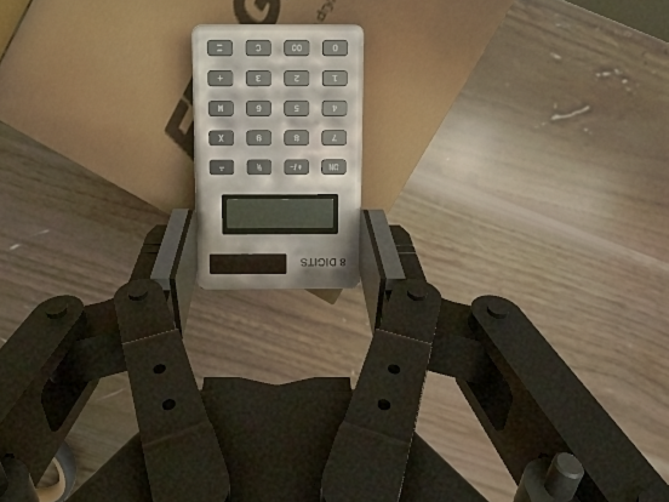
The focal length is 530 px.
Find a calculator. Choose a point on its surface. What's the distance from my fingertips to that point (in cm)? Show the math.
Where the fingertips would meet: at (278, 238), depth ~ 17.5 cm
Calculator: at (269, 184), depth ~ 17.4 cm
Forward = object depth - fingertip depth = 17.4 - 17.5 = -0.1 cm
Right of the fingertips ~ -0.3 cm
Down from the fingertips ~ -1.7 cm
Straight-line distance = sqrt(forward**2 + right**2 + down**2) = sqrt((-0.1)**2 + (-0.3)**2 + (-1.7)**2) = 1.7 cm
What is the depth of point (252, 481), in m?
0.09
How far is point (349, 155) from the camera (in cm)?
17.3
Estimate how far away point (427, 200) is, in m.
0.29
